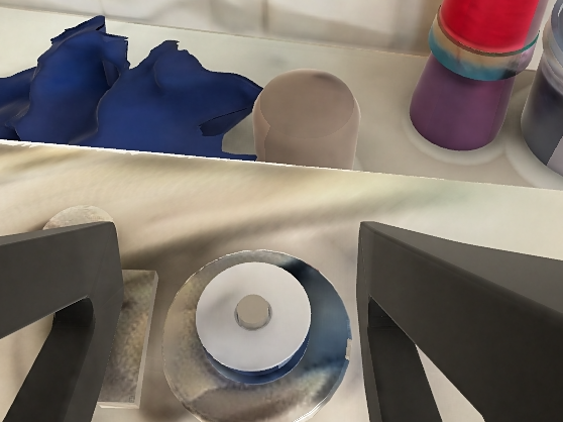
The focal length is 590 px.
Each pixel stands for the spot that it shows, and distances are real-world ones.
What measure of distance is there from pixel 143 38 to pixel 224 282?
0.415m

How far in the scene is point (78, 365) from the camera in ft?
0.270

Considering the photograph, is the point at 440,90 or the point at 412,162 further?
the point at 412,162

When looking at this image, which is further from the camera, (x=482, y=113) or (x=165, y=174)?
(x=482, y=113)

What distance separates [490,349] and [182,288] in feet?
0.295

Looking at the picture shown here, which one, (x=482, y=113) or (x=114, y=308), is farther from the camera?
(x=482, y=113)

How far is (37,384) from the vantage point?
0.080m

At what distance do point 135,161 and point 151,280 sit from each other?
43mm

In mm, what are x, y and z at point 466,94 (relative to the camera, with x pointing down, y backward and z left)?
(-75, -377, -119)

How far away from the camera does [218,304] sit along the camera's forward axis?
0.356 feet

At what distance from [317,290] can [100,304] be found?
0.153 ft

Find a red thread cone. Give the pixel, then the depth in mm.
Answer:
(493,31), 332 mm

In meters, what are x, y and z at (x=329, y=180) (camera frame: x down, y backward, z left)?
(-0.008, -0.151, -0.012)

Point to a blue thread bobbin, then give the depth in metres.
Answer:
(267,364), 0.103 metres

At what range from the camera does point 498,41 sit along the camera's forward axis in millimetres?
337

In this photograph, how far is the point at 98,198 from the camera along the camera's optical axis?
0.454ft

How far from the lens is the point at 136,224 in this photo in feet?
0.436

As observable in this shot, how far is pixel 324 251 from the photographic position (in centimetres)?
12.9

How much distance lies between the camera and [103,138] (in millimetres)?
364
